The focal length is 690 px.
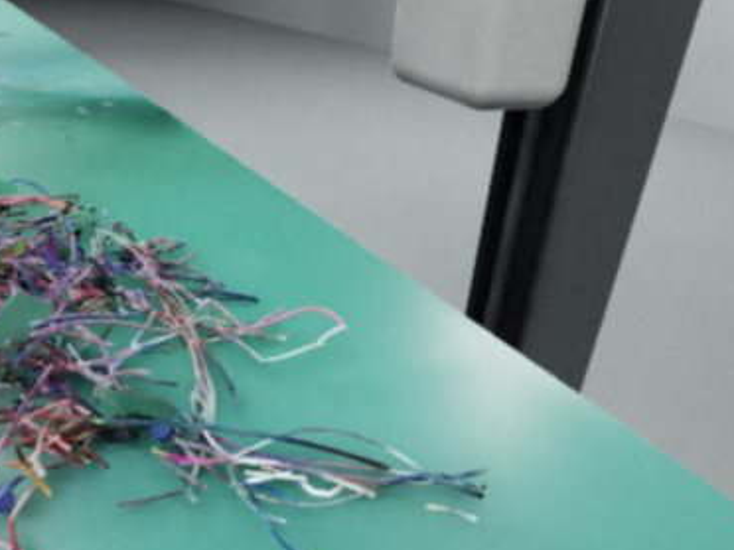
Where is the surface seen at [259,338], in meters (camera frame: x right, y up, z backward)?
(-0.047, -0.028, -0.292)

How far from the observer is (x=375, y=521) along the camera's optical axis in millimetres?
201

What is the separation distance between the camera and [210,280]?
1.090 ft

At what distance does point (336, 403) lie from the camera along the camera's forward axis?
0.844ft

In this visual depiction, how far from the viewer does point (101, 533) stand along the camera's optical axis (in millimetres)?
183

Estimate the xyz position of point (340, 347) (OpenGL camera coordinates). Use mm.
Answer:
(-12, -33, -297)

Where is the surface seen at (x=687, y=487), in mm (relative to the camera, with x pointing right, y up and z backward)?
(103, -71, -232)

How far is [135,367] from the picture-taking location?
10.48 inches

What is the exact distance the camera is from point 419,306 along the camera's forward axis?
0.341 m

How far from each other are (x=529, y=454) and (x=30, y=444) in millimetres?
169

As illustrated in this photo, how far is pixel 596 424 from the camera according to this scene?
0.857ft

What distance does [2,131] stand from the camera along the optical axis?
608 mm

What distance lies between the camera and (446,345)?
30.7cm
